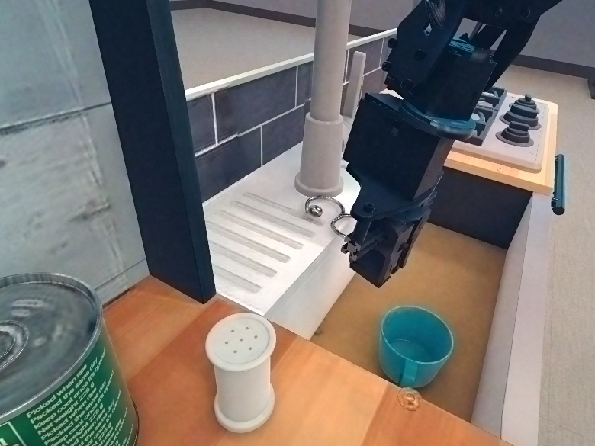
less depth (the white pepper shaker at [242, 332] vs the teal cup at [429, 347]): the white pepper shaker
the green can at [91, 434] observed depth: 15 cm
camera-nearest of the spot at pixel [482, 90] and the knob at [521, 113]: the spot at pixel [482, 90]
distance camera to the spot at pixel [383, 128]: 20 cm
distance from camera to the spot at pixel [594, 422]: 73 cm
